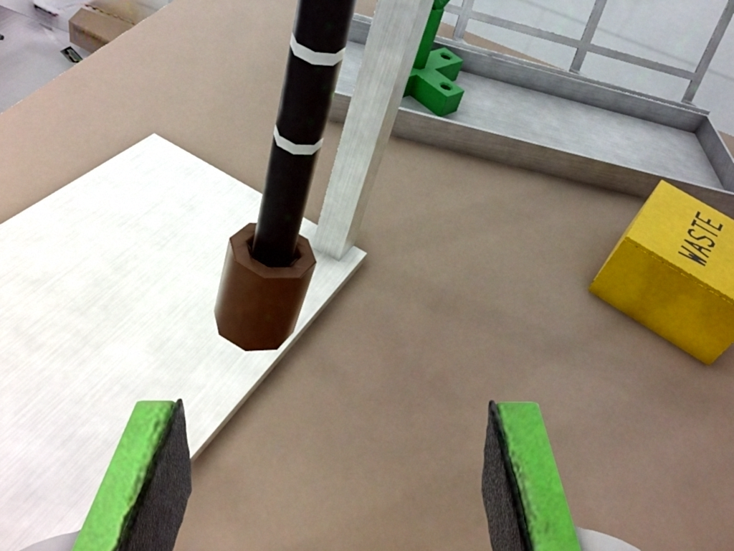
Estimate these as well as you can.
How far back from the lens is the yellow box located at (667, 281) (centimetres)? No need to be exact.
Around 43cm.
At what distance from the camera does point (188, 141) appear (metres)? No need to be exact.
Around 0.47m.
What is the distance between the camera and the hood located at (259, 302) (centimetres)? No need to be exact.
Around 20cm.
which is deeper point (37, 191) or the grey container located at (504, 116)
The grey container located at (504, 116).
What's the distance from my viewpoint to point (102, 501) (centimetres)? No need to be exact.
Around 10cm.
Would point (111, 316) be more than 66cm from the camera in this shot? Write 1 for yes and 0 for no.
0
